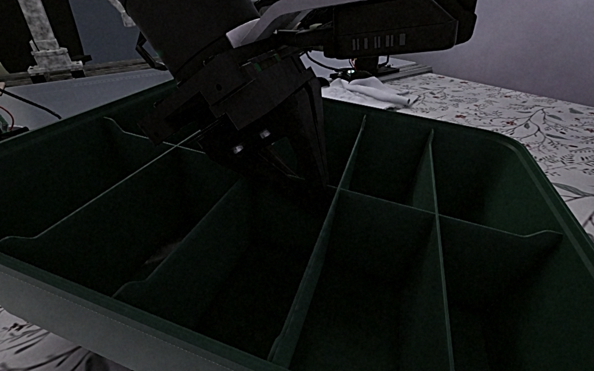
In the depth comparison of the spot at pixel <23, 286> and the spot at pixel <270, 224>, the closer one is the spot at pixel <23, 286>.
The estimated distance from the spot at pixel <270, 224> to the spot at pixel <131, 143> is 12 cm.
The camera sees the spot at pixel <131, 143> at a depth of 22 cm.
The z-distance from the camera to the spot at pixel <372, 155> is 28 cm.
The distance from the camera to the spot at pixel <397, 337> comes out to 18 cm.
